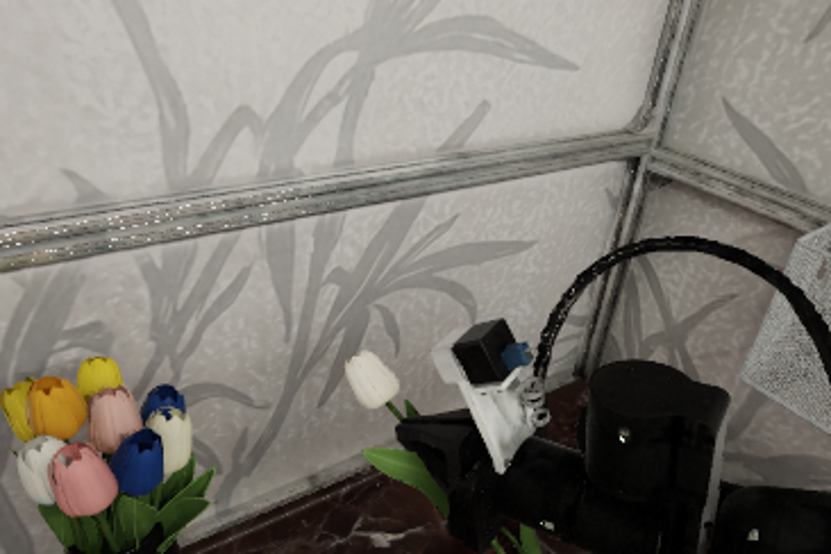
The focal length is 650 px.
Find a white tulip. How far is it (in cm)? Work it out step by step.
Pixel: (375, 384)
Opposite edges: (350, 358), (403, 418)
Size in the image = √((403 − 350)² + (418 − 358)²) = 80 px
Real size ≈ 6.2 cm
Depth = focal length × real size ÷ size in the image = 650 × 6.2 ÷ 80 = 50.4 cm
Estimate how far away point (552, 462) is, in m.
0.411
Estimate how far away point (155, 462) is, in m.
0.413
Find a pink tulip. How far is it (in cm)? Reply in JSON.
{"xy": [78, 480], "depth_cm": 38.6}
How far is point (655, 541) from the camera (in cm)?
36.5
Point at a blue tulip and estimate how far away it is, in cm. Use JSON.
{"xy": [141, 446], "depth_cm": 43.8}
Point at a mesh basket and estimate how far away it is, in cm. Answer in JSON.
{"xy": [816, 234], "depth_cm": 65.0}
